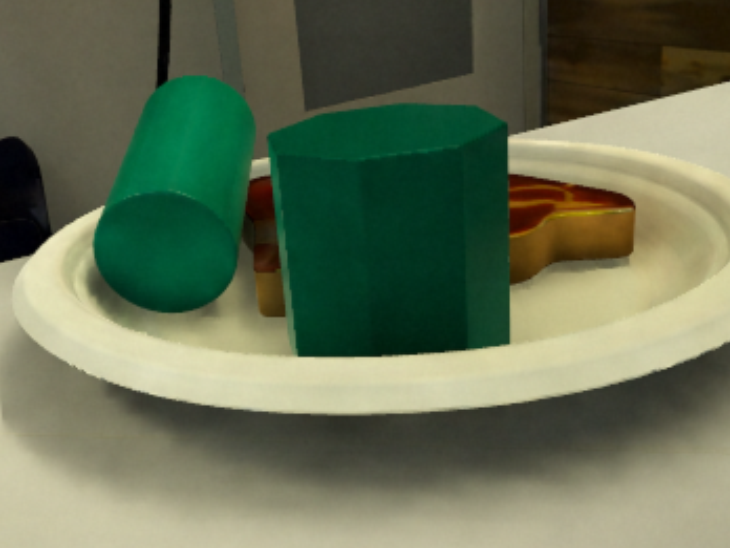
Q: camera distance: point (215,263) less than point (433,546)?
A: nope
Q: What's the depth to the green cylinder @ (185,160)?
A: about 0.187 m
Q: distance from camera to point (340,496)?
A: about 0.133 m
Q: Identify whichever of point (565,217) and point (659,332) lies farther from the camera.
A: point (565,217)
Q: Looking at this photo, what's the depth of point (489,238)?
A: about 0.153 m
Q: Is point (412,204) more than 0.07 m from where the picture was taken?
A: yep
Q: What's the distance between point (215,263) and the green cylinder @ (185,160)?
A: about 0.022 m
